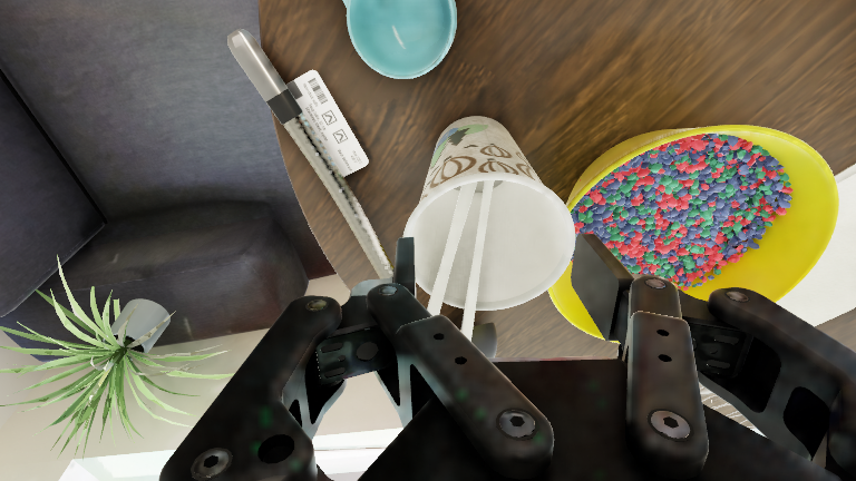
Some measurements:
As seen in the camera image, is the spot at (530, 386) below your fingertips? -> yes
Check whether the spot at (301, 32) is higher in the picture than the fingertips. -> yes
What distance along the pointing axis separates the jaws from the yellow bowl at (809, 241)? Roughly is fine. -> 4 inches
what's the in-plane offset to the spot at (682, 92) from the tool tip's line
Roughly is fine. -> 6 inches to the right and 2 inches up
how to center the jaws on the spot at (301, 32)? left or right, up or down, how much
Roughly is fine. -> 4 inches to the left and 3 inches up
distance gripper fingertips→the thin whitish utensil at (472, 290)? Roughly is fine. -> 3 inches
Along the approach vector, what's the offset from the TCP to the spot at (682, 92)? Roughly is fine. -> 6 inches
